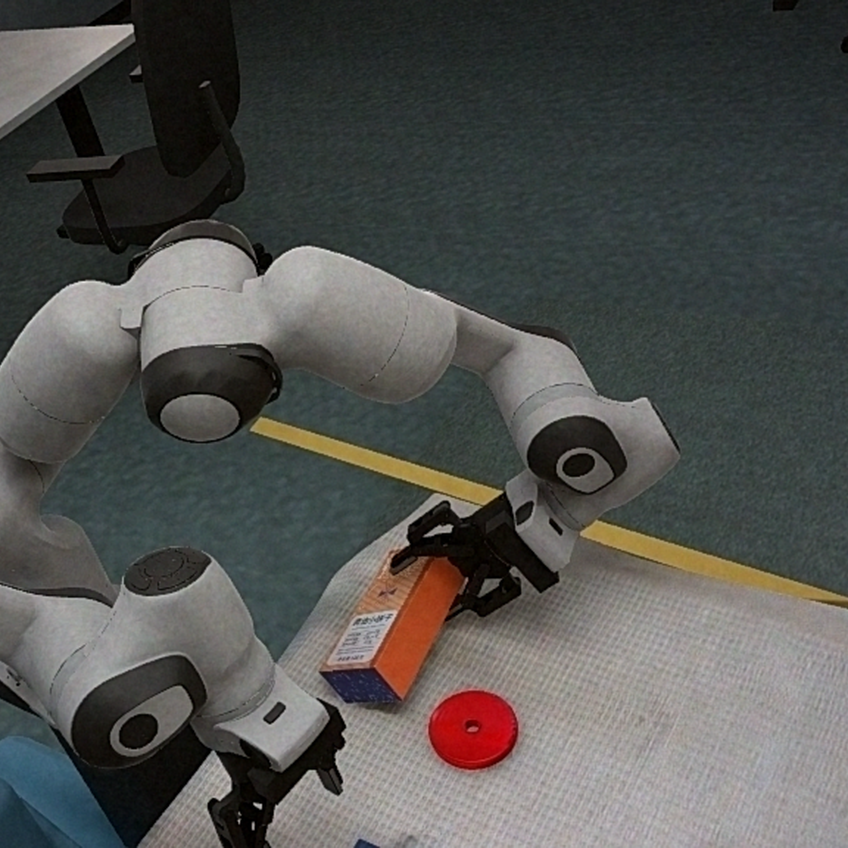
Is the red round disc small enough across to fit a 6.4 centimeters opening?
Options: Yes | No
No
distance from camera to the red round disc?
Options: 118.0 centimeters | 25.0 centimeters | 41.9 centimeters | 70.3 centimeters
118.0 centimeters
